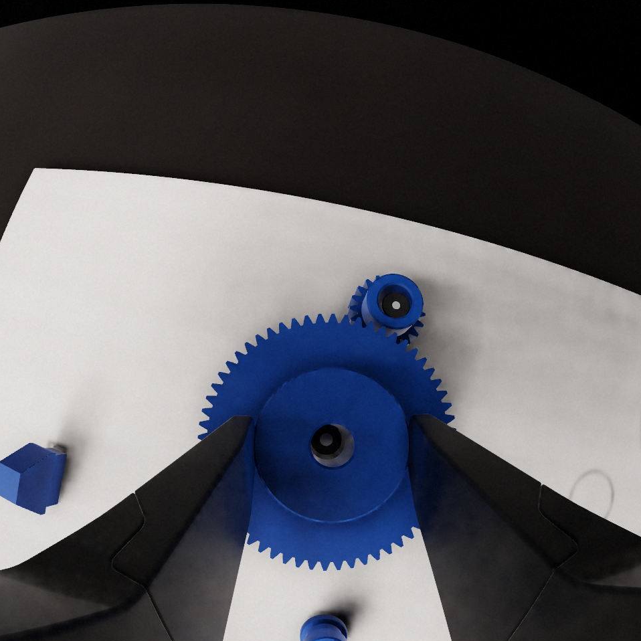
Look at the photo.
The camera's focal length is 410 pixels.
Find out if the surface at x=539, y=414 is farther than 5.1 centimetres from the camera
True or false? True
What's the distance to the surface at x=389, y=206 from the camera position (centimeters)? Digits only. 14.4
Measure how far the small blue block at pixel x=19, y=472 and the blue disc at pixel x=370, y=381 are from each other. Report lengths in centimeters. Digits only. 9.7
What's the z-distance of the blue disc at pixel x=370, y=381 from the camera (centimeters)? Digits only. 8.5
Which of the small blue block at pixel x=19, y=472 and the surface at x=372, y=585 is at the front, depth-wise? small blue block at pixel x=19, y=472
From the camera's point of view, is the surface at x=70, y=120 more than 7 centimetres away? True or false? True
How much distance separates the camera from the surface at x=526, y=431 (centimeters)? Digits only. 11.9
